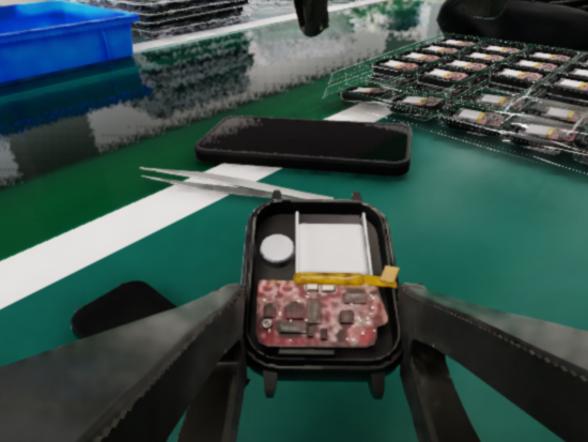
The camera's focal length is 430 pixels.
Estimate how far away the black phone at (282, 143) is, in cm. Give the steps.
Physical size ≈ 16.4 cm
Opposite edges: (199, 139), (411, 150)
Size in pixels = √((411 - 199)² + (150 - 139)²) = 212 px
Distance = focal length × physical size / size in pixels = 430 × 16.4 / 212 = 33.3 cm
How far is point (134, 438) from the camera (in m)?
0.033
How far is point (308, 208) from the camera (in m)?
0.116
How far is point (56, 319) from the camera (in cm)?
19.8
